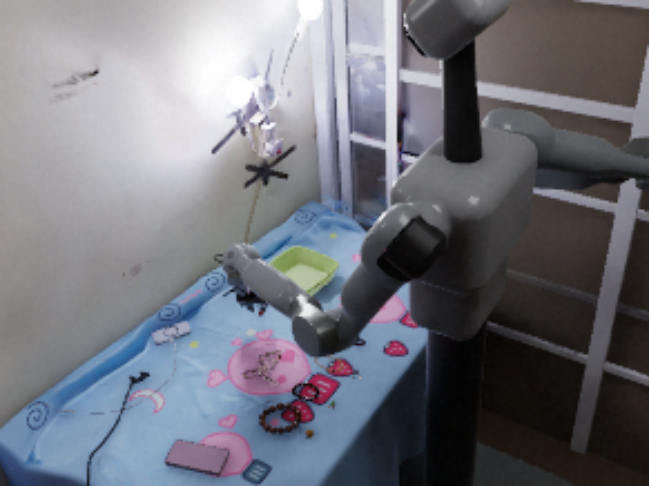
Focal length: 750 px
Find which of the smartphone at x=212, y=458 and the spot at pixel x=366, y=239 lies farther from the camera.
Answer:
smartphone at x=212, y=458
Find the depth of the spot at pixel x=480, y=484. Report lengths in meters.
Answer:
2.16
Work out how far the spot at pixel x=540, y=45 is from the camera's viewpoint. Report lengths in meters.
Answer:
1.92
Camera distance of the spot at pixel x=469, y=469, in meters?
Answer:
1.90
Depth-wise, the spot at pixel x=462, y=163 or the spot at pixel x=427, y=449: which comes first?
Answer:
spot at pixel x=462, y=163
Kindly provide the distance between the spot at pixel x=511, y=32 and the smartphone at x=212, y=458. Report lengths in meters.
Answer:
1.28
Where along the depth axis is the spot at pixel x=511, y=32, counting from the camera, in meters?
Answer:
1.94
